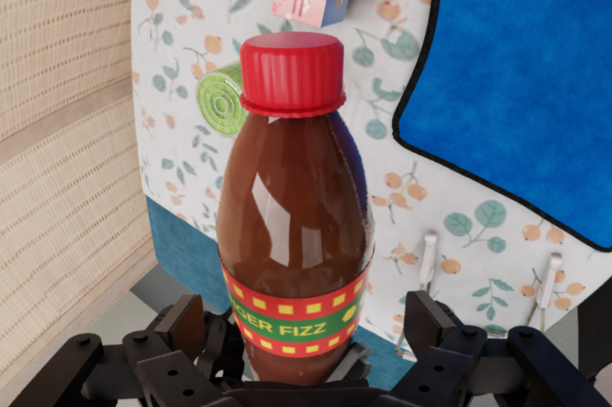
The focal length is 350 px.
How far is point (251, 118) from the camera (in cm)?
10.5
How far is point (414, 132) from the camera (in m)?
0.326
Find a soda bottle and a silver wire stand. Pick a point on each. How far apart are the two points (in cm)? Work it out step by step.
Soda bottle: at (318, 230), depth: about 10.7 cm
Silver wire stand: at (544, 297), depth: about 31.4 cm
Gap in the image plane: about 28.0 cm
Depth gap = 31.4 - 10.7 = 20.7 cm
Distance = sqrt(gap in the image plane^2 + depth gap^2) = sqrt(28.0^2 + 20.7^2) = 34.8 cm
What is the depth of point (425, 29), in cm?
27.1
